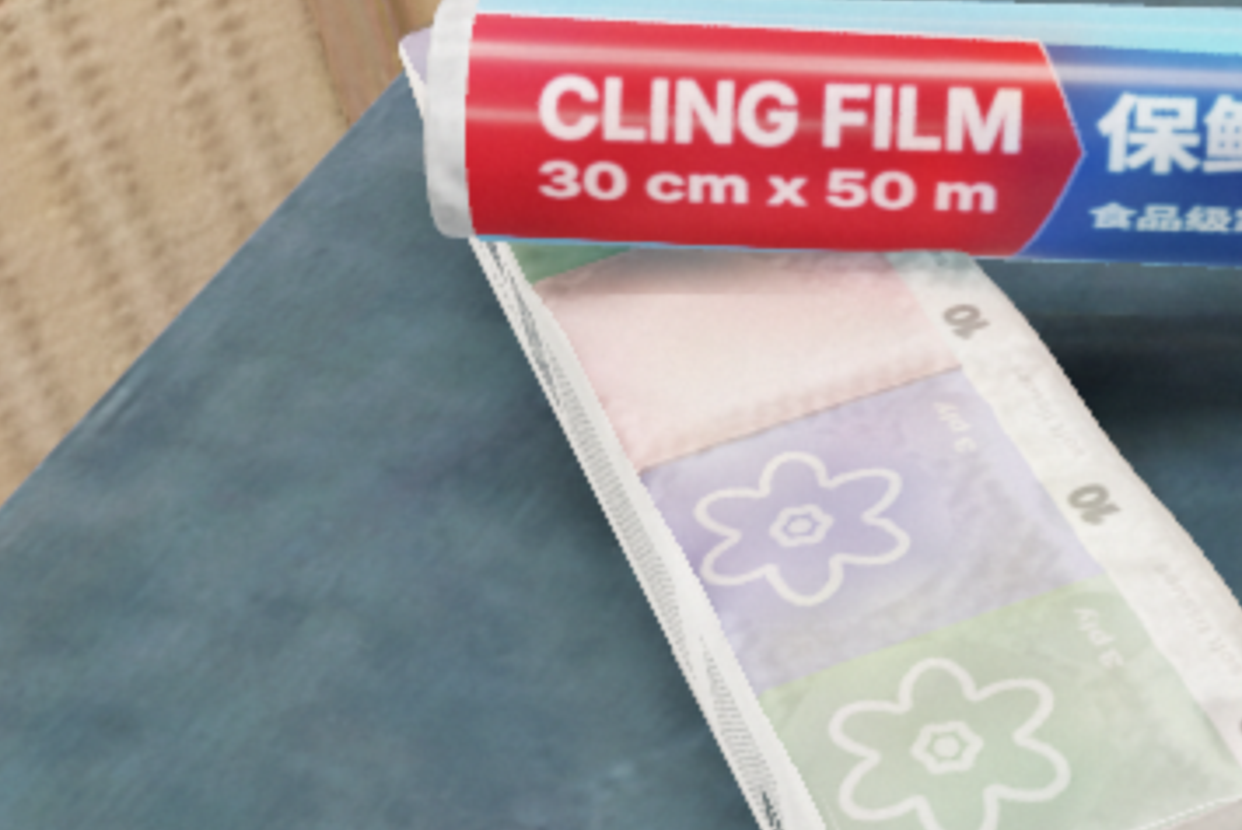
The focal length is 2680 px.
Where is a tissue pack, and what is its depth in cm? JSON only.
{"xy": [946, 611], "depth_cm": 40.6}
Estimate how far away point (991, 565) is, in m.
0.412
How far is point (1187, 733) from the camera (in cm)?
38.1
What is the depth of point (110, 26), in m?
1.036
